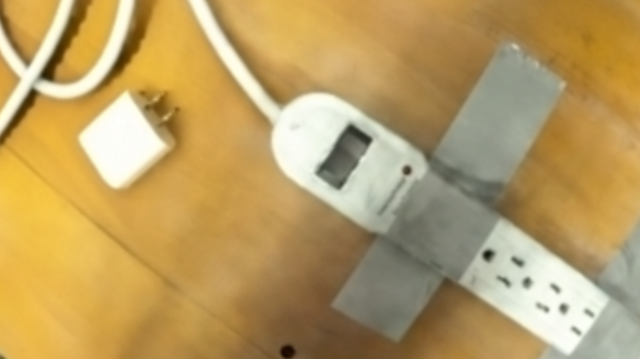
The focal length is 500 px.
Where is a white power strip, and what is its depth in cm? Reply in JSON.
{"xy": [315, 118], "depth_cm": 25.6}
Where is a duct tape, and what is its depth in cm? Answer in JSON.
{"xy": [445, 222], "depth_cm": 25.1}
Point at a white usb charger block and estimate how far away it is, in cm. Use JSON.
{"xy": [127, 132], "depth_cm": 27.0}
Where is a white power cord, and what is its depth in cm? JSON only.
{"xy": [103, 67], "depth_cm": 27.6}
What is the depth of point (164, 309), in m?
0.303
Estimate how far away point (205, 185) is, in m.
0.295
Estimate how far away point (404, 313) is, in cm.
28.4
